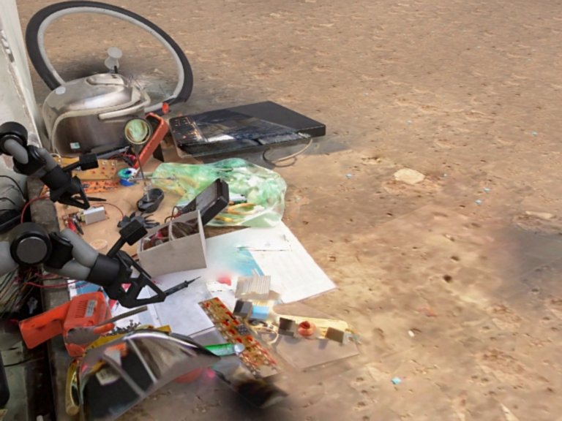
What's the depth to the white cardboard parts box near (162,242)?
[1] 1.2 metres [2] 0.3 metres [3] 0.6 metres
=> 1
Find the depth of the circuit board near (227,324).
[1] 2.3 metres [2] 0.5 metres [3] 1.1 metres [4] 5.0 metres
=> 3
What depth would a depth sensor at the camera report for the black flat rectangular slab near (258,119)?
[1] 0.9 metres [2] 1.8 metres
=> 2
